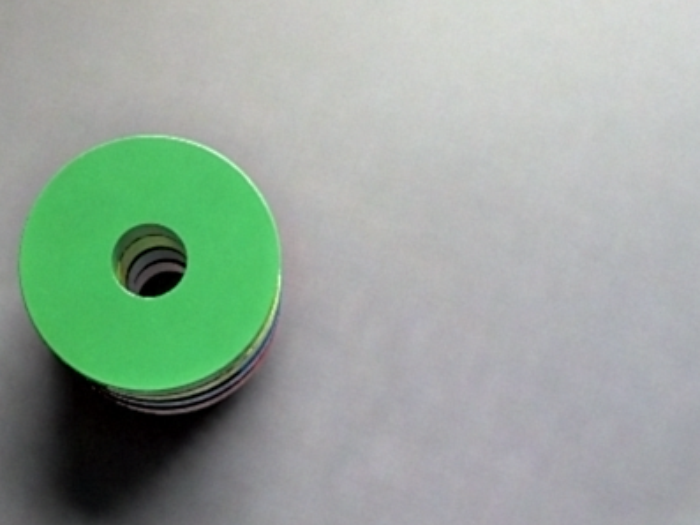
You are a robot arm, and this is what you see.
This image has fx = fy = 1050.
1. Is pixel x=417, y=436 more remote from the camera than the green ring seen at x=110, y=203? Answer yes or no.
yes
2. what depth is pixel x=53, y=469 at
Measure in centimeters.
about 20.0 centimeters
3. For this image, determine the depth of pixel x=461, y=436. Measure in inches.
about 8.2 inches
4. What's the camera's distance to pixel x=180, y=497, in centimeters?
about 20.1 centimeters
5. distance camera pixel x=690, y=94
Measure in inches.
about 8.9 inches
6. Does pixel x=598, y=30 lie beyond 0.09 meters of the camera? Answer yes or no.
yes
